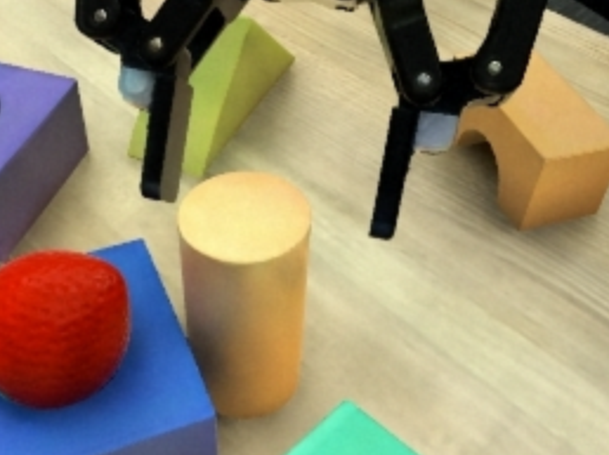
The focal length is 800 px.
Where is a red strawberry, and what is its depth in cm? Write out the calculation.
Position in the image: (36, 317)
Opposite edges: (48, 250), (48, 410)
Span in pixels = 410 - 250 = 160 px
Physical span ≈ 4.4 cm
Depth = focal length · physical span / span in pixels = 800 · 4.4 / 160 = 22.0 cm
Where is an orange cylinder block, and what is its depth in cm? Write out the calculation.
Position in the image: (256, 317)
Opposite edges: (184, 295), (306, 295)
Span in pixels = 306 - 184 = 122 px
Physical span ≈ 3.6 cm
Depth = focal length · physical span / span in pixels = 800 · 3.6 / 122 = 23.6 cm
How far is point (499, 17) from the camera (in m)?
0.22
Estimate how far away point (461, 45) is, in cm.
42.9
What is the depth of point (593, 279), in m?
0.31
